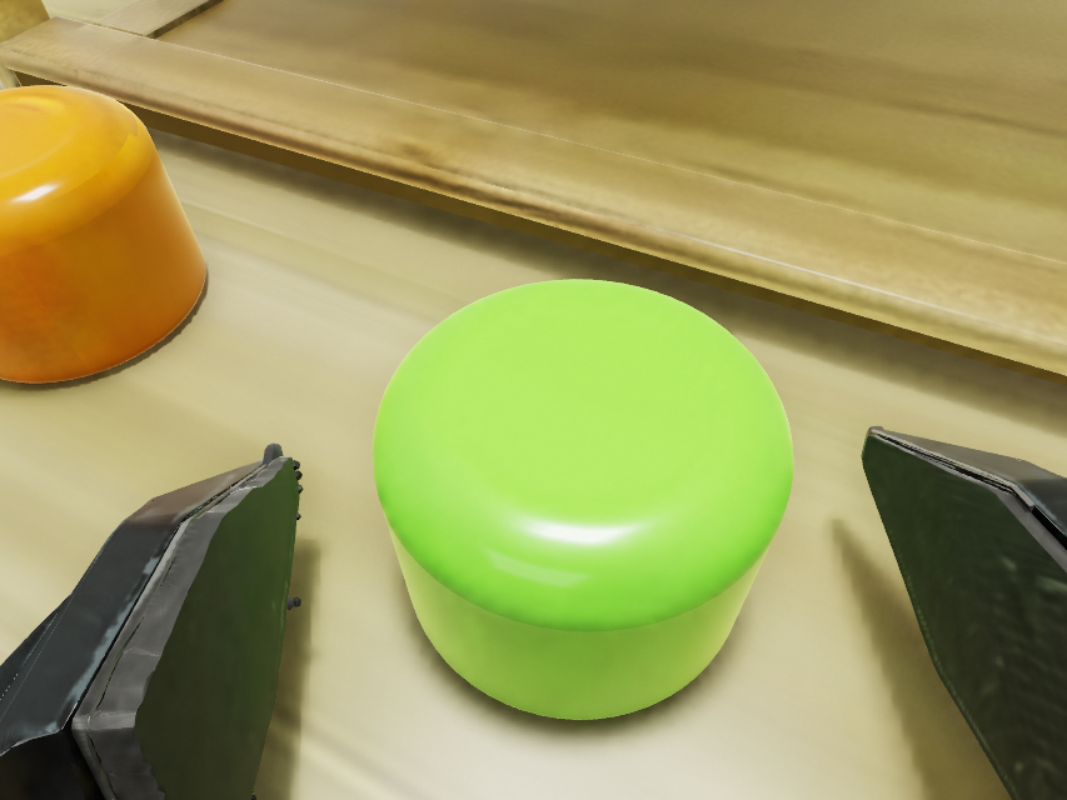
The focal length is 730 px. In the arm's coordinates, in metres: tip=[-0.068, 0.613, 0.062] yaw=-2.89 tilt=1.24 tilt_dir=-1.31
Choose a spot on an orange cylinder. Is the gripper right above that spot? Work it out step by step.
Orange cylinder: pixel (94, 315)
Spot straight below the gripper: (569, 520)
Gap right in the picture ≈ -0.086 m
Gap up in the picture ≈ 0.041 m
Picture right, in the arm's axes = (cos(yaw), sin(yaw)) = (cos(-2.89), sin(-2.89)) = (-0.969, -0.249)
Picture up, in the arm's axes = (-sin(yaw), cos(yaw)) = (0.249, -0.969)
Move = gap right × picture right + gap up × picture up = -0.086 × (-0.969, -0.249) + 0.041 × (0.249, -0.969) = (0.094, -0.018) m
New position = tip + move = (-0.068, 0.613) + (0.094, -0.018) = (0.026, 0.595) m
Distance to move = √(0.094² + (-0.018)²) = 0.096 m
Lined up (within 0.02 m)? 0.096 ≥ 0.02, so no
